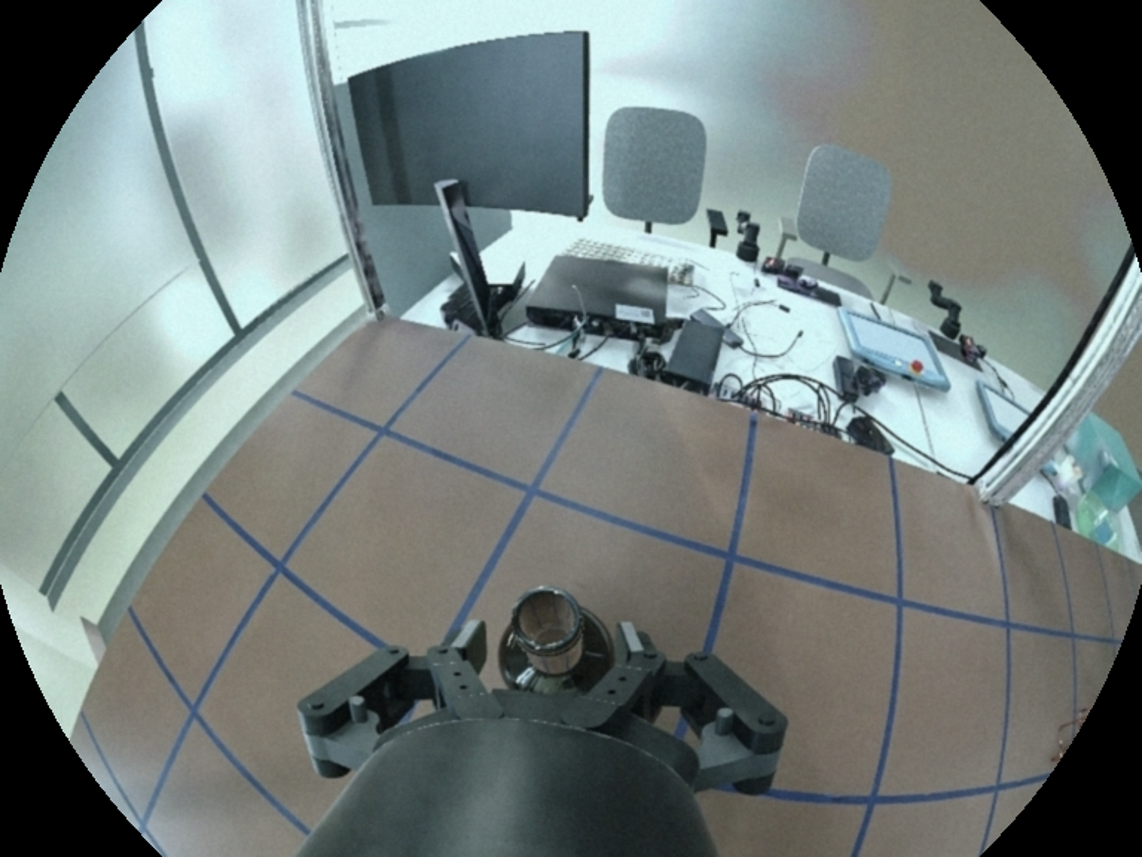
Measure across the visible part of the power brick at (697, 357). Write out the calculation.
Real size ~ 8.5 cm
Endpoints: (672, 350), (716, 363)
Apparent size = sqrt((716 - 672)**2 + (363 - 350)**2) = 46 px
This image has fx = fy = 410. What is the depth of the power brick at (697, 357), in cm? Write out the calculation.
Depth = focal length * real size / apparent size = 410 * 8.5 / 46 = 75.8 cm
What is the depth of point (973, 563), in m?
0.362
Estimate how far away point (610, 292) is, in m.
0.820
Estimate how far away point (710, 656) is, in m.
0.128
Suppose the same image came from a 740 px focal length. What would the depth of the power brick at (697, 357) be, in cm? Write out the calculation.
Depth = focal length * real size / apparent size = 740 * 8.5 / 46 = 136.7 cm
